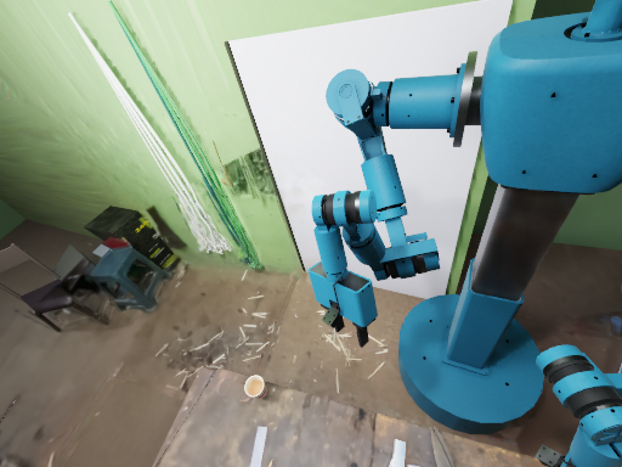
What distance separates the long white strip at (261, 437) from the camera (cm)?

Around 70.6 cm

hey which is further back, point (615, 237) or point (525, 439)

Point (615, 237)

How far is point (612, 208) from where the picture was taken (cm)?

Around 168.2 cm

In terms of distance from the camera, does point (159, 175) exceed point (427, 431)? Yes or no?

Yes

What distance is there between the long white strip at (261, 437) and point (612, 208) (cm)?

Around 205.4 cm

